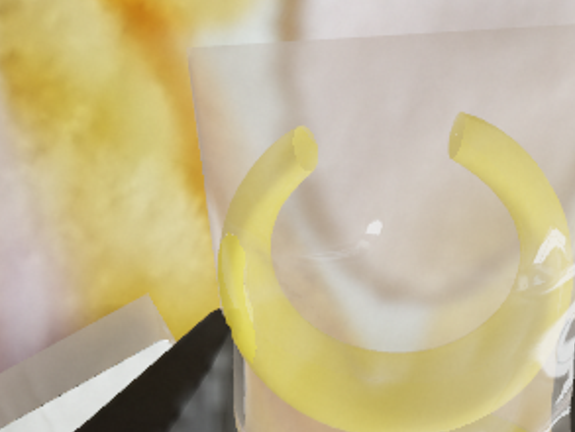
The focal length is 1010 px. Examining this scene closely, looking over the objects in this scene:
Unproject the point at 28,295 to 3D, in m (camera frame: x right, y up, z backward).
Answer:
(-0.050, -0.015, -0.206)

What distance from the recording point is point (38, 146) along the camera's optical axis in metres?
0.193

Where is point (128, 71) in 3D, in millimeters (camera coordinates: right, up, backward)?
(-29, 26, -185)

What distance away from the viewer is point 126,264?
7.89 inches

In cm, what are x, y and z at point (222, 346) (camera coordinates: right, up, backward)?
(-0.6, -1.3, -10.1)

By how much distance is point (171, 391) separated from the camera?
8.9 centimetres

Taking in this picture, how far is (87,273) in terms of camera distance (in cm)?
20.2

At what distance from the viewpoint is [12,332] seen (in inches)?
8.20

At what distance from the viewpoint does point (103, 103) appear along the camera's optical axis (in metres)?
0.188

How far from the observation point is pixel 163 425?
8.3cm

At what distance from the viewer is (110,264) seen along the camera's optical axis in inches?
7.90

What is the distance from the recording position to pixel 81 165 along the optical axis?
0.636ft
